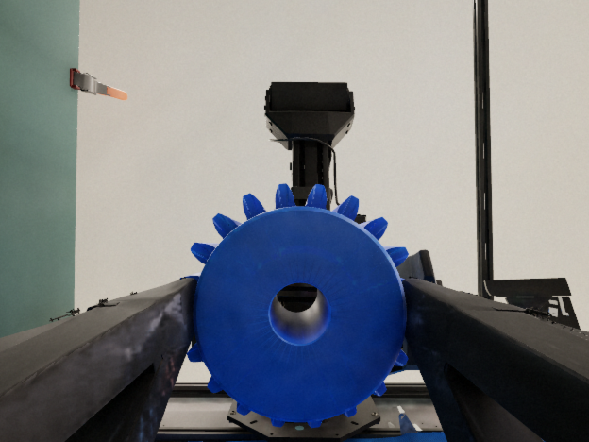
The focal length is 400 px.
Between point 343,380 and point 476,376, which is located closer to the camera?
point 476,376

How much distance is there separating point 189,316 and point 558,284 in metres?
0.619

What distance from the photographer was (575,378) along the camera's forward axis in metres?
0.045

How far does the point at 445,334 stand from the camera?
7.6 cm

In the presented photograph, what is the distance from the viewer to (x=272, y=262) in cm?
9.3

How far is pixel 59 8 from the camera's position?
2.202 ft

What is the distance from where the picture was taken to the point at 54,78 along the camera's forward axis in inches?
25.79

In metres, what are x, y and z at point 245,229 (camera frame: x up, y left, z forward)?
(-0.002, 0.011, 0.093)

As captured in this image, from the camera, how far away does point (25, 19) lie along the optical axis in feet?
1.923

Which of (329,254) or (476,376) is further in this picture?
(329,254)

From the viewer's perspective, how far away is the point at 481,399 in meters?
0.074

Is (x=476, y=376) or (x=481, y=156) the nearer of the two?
(x=476, y=376)

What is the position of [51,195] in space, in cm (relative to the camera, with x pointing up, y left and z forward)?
(4.2, 39.5, 64.6)

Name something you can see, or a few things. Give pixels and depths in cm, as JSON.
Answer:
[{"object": "blue gear", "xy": [325, 365], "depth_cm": 9.1}]

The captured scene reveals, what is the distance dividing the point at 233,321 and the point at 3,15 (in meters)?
0.662

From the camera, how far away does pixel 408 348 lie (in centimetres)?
21.1

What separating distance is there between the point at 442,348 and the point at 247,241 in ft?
0.154

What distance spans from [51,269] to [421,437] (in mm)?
608
